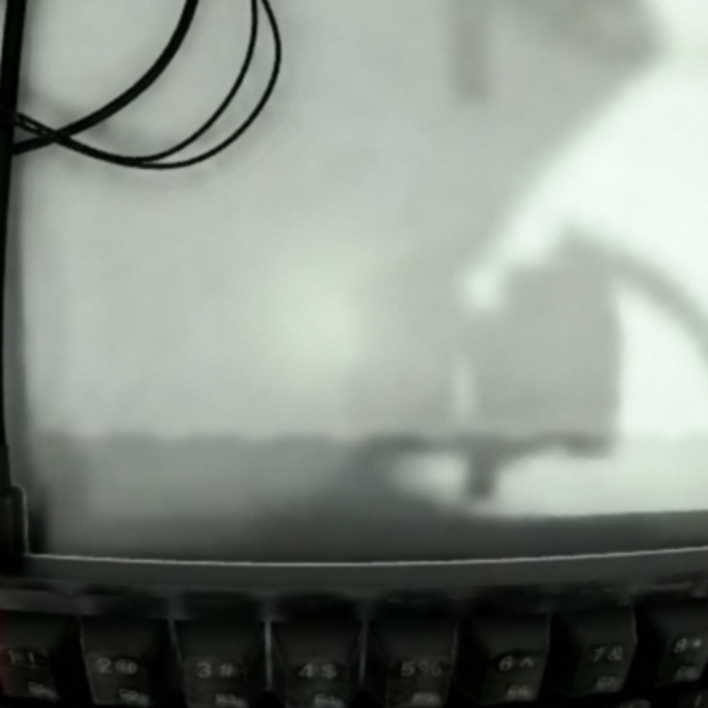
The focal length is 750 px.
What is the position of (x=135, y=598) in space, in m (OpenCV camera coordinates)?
(-0.044, 0.049, 0.140)

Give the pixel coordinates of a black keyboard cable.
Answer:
(4, 524)

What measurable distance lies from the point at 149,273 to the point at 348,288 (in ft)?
0.139

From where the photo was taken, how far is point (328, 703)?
0.132 m

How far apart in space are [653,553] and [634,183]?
0.267 feet

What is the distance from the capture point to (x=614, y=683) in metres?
0.136

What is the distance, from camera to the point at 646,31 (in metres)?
0.150

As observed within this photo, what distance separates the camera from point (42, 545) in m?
0.161

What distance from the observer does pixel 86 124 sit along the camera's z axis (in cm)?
14.3

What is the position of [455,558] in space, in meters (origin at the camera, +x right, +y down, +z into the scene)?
(0.024, 0.048, 0.169)

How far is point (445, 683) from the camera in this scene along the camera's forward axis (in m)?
0.132

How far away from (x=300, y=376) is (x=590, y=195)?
0.075m

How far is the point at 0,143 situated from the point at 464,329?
0.347ft

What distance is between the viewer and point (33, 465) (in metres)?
0.158

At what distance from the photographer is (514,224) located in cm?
15.6
